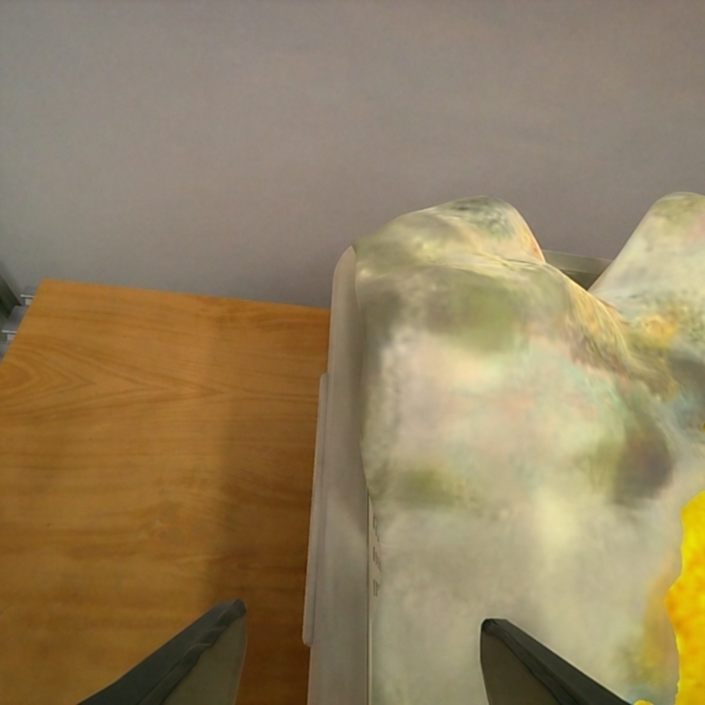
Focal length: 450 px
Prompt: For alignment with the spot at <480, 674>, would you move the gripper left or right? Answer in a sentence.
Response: To line up with the spot at <480, 674>, the gripper must shift right.

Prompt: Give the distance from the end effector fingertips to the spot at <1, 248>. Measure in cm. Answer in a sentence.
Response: The gap between the jaw tips and the spot at <1, 248> is about 33 centimeters.

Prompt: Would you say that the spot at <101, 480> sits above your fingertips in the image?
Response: Yes.

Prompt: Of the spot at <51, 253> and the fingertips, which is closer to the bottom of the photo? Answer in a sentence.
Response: The fingertips are nearer the bottom of the photo than the spot at <51, 253>.

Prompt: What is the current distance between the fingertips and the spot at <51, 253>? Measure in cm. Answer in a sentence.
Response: The gap between the jaw tips and the spot at <51, 253> is about 31 centimeters.

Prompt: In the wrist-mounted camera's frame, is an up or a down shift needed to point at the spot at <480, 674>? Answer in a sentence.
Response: To face the spot at <480, 674> head-on, the arm should shift in its camera frame down.

